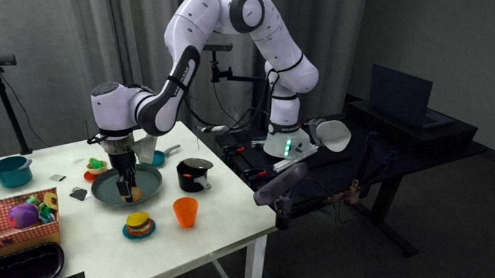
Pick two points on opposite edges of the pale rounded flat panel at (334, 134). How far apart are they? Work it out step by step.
Physical size ≈ 16.2 cm
Edge pixels: (322, 122), (346, 146)
Size in the image = √((346 - 322)² + (146 - 122)²) = 34 px
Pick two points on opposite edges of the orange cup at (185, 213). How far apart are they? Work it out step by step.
Physical size ≈ 9.9 cm
Edge pixels: (185, 197), (185, 228)
Size in the image = 228 - 197 = 31 px
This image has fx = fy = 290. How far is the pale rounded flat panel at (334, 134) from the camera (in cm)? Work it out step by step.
Depth = focal length · physical size / size in the image = 290 · 16.2 / 34 = 138.2 cm
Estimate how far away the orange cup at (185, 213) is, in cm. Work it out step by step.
Depth = focal length · physical size / size in the image = 290 · 9.9 / 31 = 92.6 cm
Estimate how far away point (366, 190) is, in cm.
117.6
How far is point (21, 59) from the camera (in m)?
1.557
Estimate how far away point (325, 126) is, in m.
1.349
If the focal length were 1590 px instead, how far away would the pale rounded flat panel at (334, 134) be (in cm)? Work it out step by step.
Depth = focal length · physical size / size in the image = 1590 · 16.2 / 34 = 757.6 cm
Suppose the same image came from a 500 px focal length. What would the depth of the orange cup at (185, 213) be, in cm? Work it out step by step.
Depth = focal length · physical size / size in the image = 500 · 9.9 / 31 = 159.7 cm
